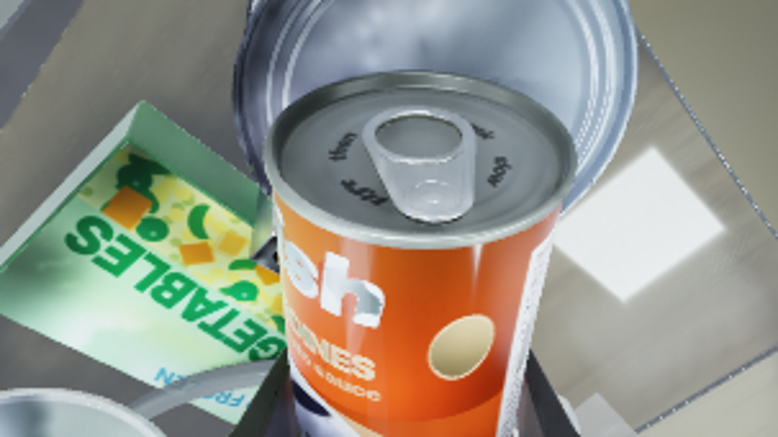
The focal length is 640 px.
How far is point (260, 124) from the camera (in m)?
0.134
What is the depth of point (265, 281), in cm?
17.3
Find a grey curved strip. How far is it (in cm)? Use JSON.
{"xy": [188, 392], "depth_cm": 18.7}
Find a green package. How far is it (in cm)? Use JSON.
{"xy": [93, 271], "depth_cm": 16.3}
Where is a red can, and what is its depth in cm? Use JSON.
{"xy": [445, 335], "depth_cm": 10.6}
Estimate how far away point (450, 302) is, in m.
0.101
